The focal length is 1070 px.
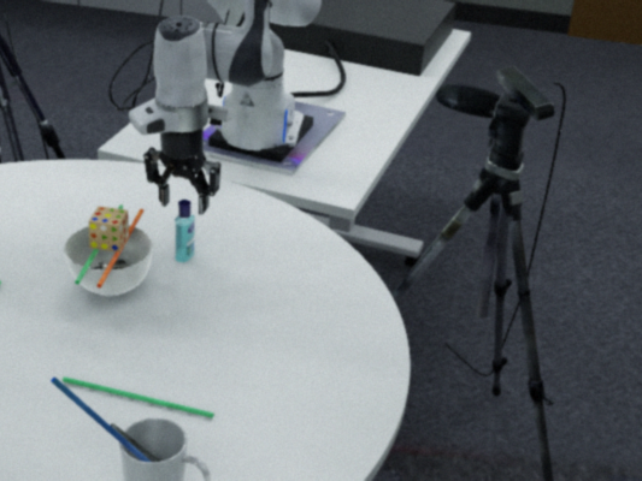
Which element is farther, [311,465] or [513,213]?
[513,213]

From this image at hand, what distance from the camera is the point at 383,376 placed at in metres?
1.732

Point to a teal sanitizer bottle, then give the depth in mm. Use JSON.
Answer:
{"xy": [187, 238], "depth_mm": 1946}

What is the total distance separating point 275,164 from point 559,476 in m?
1.053

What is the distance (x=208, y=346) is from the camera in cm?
176.6

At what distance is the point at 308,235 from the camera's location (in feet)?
6.831

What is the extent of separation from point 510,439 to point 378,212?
3.700 ft

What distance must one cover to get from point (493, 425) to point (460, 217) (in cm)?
86.4

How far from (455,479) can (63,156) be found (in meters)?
1.265

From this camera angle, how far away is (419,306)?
3176mm

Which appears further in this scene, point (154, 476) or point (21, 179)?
point (21, 179)

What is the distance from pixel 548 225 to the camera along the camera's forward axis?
11.897ft

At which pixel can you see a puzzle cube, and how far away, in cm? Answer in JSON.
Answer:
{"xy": [101, 223], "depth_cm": 179.5}

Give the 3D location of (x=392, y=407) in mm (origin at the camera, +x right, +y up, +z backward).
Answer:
(111, -261, -1671)

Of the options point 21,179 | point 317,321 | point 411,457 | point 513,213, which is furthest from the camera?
point 411,457

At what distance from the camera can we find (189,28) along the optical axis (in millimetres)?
1737

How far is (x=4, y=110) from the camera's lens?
2.367 metres

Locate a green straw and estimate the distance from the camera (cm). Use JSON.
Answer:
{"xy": [122, 393], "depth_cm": 164.4}

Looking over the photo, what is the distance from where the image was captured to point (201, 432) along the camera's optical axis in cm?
159.3

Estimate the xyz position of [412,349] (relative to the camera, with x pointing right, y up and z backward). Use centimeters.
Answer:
(25.6, -30.5, -299.7)

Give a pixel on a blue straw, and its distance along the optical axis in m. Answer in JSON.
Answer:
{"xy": [125, 443], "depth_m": 1.418}
